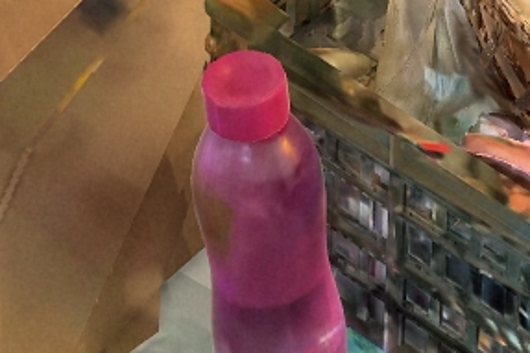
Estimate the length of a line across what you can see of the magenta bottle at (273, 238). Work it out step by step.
Physical size: about 7.3 cm
Endpoints: (205, 248), (324, 232)
Apparent size = sqrt((324 - 205)^2 + (248 - 232)^2) = 120 px
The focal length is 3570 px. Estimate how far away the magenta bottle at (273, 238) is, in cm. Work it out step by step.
Distance = focal length * physical size / apparent size = 3570 * 7.3 / 120 = 217.2 cm
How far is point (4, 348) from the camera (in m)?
2.301
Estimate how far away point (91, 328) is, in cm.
229.3
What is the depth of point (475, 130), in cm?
222.2
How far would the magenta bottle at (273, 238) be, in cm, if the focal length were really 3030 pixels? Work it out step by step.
Distance = focal length * physical size / apparent size = 3030 * 7.3 / 120 = 184.3 cm
